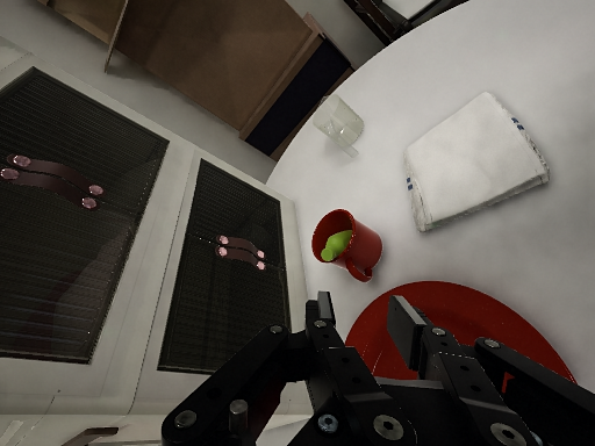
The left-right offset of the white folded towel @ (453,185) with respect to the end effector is 0.168 metres to the right.
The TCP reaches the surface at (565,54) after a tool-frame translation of 0.295 metres to the right, 0.234 metres up and 0.231 metres forward.
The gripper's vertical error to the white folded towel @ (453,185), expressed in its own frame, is 0.070 metres up.
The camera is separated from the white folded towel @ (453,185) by 0.375 metres.
